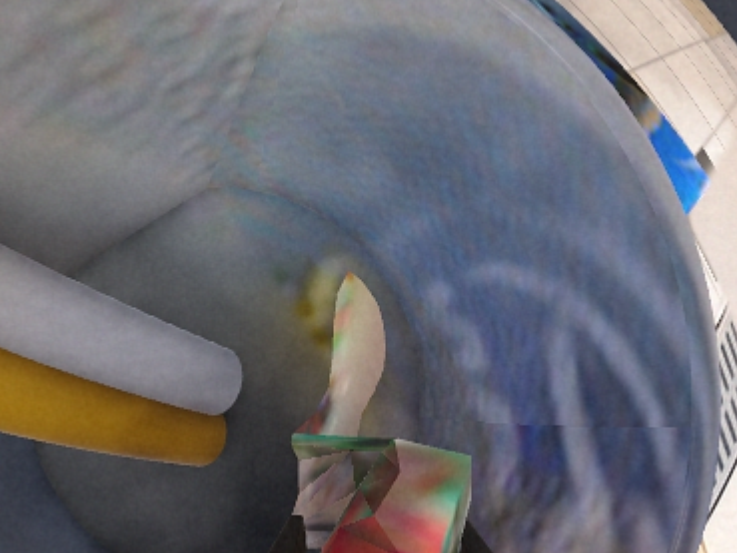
Is point (680, 178) at a shallower depth than point (210, 64)?
1) Yes
2) No
-> 2
Give me the range from the camera to point (556, 244).
1) 7.4 cm
2) 10.7 cm
3) 21.9 cm
4) 15.3 cm
-> 4
Relative to the camera, is point (682, 86) nearer than point (150, 182)?
1) Yes
2) No
-> 2
Tell me the distance from the camera to point (118, 274).
1) 53.6 cm
2) 33.1 cm
3) 86.7 cm
4) 20.5 cm
-> 4
